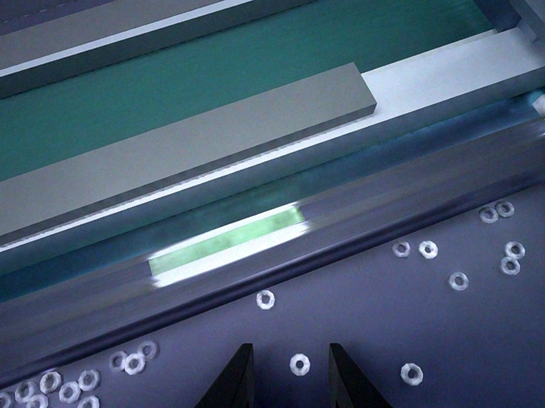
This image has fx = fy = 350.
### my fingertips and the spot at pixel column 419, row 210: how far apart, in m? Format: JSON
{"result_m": 0.064}

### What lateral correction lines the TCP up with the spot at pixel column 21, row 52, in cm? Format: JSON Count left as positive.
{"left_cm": 11.2}

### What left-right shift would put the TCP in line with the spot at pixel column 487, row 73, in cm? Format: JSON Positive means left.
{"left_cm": -7.3}

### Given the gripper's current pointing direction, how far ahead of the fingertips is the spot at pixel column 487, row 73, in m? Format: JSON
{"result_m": 0.061}

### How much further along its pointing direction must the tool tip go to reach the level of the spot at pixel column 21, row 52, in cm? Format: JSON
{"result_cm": 7.2}

